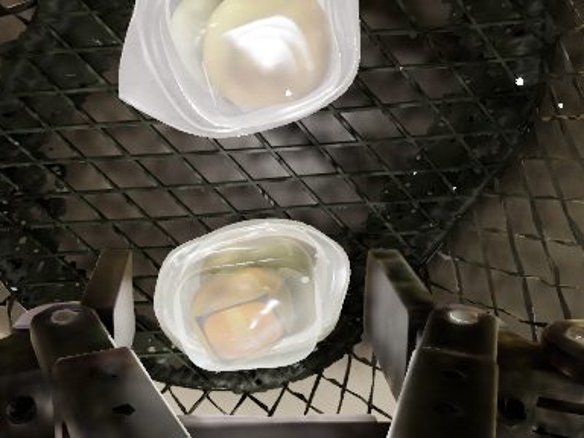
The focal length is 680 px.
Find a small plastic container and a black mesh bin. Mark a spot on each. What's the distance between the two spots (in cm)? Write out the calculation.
Small plastic container: pixel (206, 280), depth ~ 14.6 cm
Black mesh bin: pixel (43, 72), depth ~ 15.1 cm
Offset across the image ~ 5.9 cm
Depth offset = 15.1 - 14.6 = 0.5 cm
Straight-line distance = sqrt(offset across the image**2 + depth offset**2) = sqrt(5.9**2 + 0.5**2) = 5.9 cm
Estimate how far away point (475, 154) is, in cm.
16.3
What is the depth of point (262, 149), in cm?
16.0
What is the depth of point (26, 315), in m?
0.133
